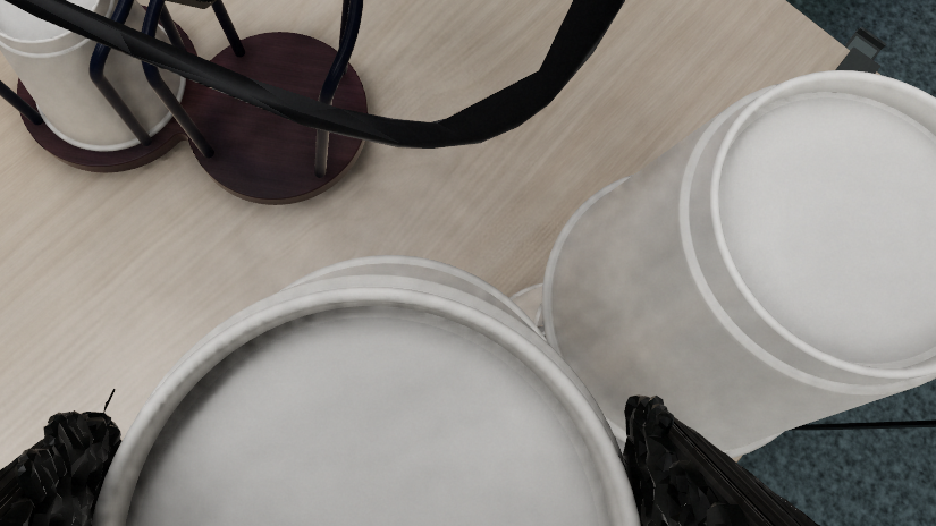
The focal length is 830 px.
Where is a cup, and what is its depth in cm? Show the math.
Location: (884, 236)
Endpoints: (709, 120), (852, 407)
Size in the image = sqrt((852 - 709)^2 + (407 - 120)^2) = 321 px
Real size: about 6.1 cm
Distance from the camera = focal length * real size / size in the image = 830 * 6.1 / 321 = 15.8 cm
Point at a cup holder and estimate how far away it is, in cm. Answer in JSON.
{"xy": [259, 160], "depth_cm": 48.4}
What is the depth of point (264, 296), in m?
0.472
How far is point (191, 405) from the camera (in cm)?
9.7
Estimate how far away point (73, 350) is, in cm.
45.9
